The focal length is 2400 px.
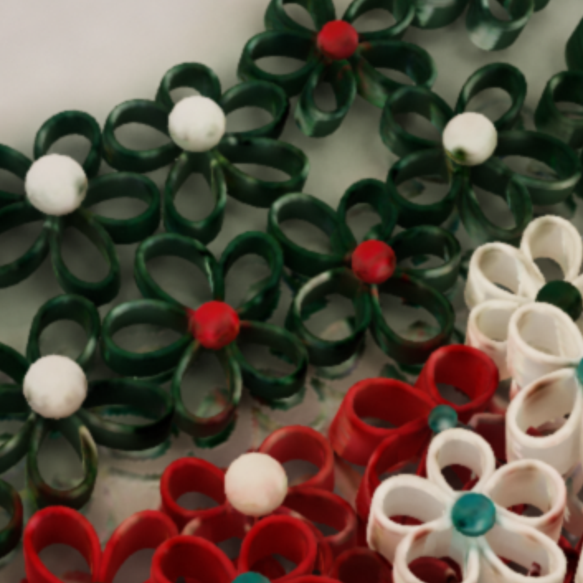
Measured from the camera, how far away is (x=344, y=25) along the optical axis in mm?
576

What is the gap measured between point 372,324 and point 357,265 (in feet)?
0.046

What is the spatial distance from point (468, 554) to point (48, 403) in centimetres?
9.6

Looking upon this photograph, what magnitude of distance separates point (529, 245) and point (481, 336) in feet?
0.091

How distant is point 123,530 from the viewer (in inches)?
20.08

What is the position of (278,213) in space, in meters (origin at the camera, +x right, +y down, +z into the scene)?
(-0.003, -0.018, 0.560)

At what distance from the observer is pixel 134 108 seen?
568mm

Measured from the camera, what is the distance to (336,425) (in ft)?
1.751

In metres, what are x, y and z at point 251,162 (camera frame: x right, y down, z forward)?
(-0.009, -0.031, 0.573)

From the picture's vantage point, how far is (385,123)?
1.873 ft

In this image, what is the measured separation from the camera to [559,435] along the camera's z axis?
513 mm

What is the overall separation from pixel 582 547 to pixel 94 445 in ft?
0.352

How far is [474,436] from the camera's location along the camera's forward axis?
1.682 feet

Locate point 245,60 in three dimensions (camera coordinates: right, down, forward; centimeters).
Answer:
(-1.1, -5.6, 57.7)

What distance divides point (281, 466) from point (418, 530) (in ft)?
0.114

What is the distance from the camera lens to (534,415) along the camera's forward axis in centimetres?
52.6

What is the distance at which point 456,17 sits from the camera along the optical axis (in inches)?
23.48
